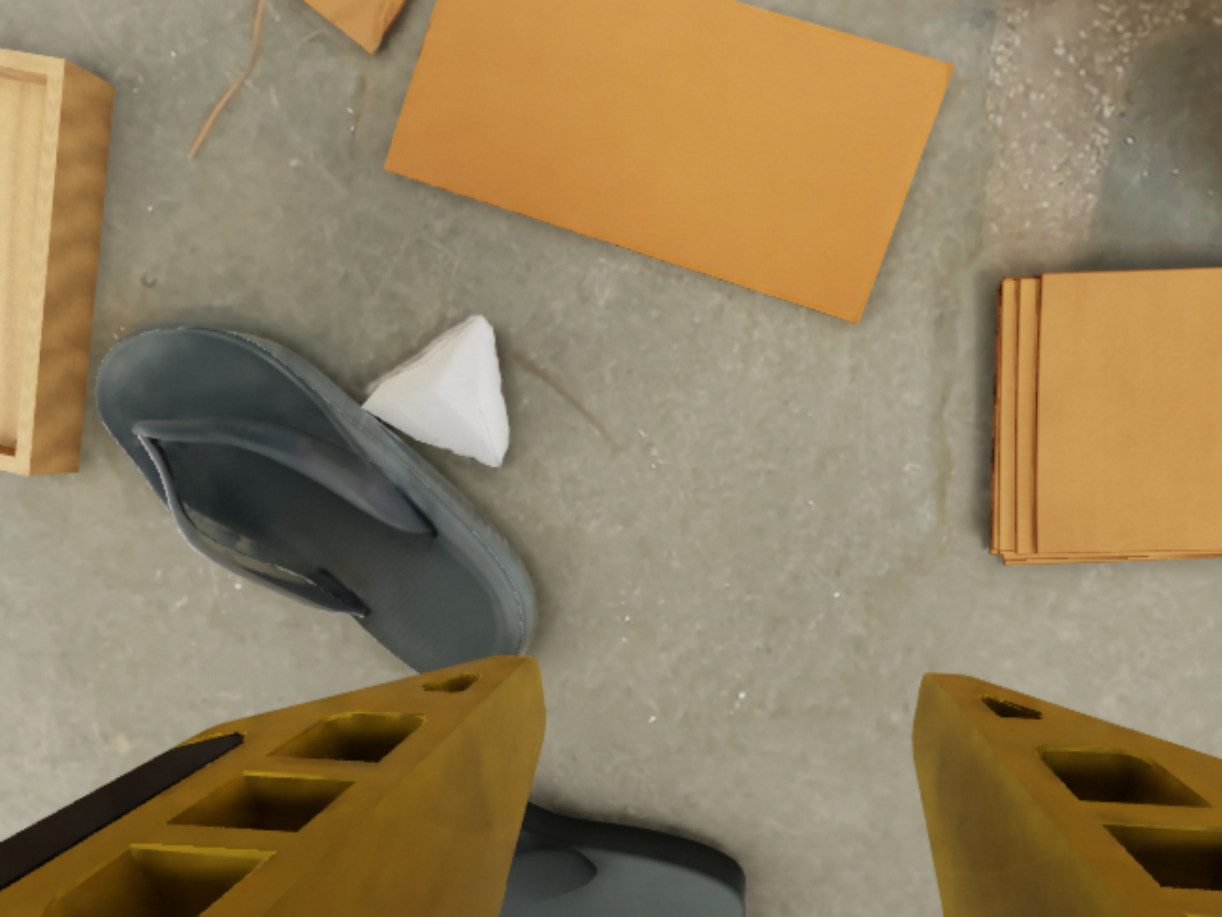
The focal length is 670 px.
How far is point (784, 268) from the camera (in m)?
0.316
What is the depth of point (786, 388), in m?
0.325
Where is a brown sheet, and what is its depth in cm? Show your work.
Location: (793, 217)
Edges: (423, 37), (905, 194)
Apparent size = sqrt((905 - 423)**2 + (194 - 37)**2) = 507 px
Physical size ~ 24.0 cm
Depth = focal length * physical size / apparent size = 670 * 24.0 / 507 = 31.7 cm
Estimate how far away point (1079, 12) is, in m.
0.299
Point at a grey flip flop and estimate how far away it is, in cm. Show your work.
Location: (241, 411)
Edges: (249, 581), (382, 424)
Apparent size = sqrt((382 - 249)**2 + (581 - 424)**2) = 206 px
Physical size ~ 9.1 cm
Depth = focal length * physical size / apparent size = 670 * 9.1 / 206 = 29.6 cm
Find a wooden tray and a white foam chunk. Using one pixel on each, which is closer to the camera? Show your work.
Wooden tray: at (40, 443), depth ~ 33.9 cm
White foam chunk: at (462, 381), depth ~ 30.4 cm
Depths: 30.4 < 33.9
Answer: white foam chunk
